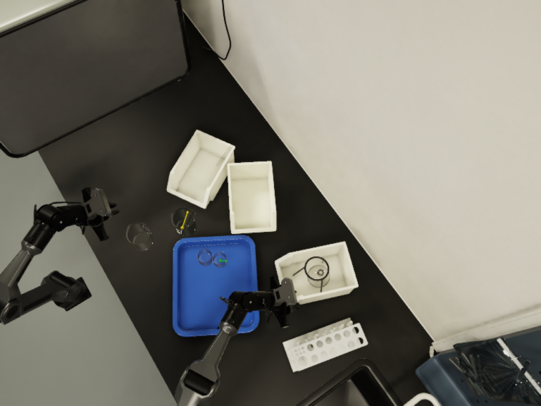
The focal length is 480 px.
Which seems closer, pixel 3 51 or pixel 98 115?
pixel 3 51

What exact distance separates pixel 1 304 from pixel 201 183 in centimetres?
78.7

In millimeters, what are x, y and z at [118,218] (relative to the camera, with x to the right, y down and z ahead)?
(-545, 57, 1723)

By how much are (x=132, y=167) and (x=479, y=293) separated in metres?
1.25

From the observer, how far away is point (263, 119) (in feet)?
6.26

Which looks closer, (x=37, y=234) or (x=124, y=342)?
(x=37, y=234)

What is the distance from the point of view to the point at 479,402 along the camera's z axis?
144.6 cm

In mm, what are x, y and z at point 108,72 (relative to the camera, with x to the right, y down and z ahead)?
(-566, -453, 1672)

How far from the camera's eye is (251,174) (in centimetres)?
177.4

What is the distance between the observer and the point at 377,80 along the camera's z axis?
1.11 meters

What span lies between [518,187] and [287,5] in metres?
0.76

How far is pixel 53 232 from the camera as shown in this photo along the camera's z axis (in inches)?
49.82

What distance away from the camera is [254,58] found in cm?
169.0

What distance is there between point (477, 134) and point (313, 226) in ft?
2.90

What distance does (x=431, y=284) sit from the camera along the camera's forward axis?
141.4cm

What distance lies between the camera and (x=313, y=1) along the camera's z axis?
117.1 cm

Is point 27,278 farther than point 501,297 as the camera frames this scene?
Yes
